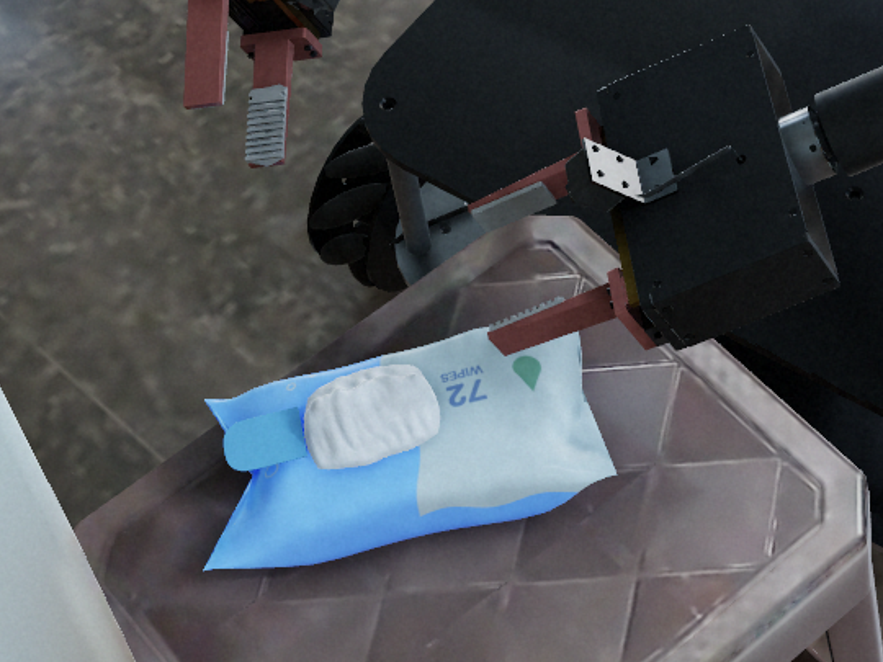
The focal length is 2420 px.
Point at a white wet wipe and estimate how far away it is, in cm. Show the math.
Position in the image: (372, 404)
Edges: (304, 437), (433, 394)
Size in the image = sqrt((433 - 304)**2 + (437 - 394)**2) = 136 px
True size ~ 7.1 cm
Distance = focal length * true size / size in the image = 2420 * 7.1 / 136 = 126.3 cm
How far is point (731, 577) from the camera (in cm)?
126.4
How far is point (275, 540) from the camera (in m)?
1.25
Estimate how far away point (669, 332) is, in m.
1.16
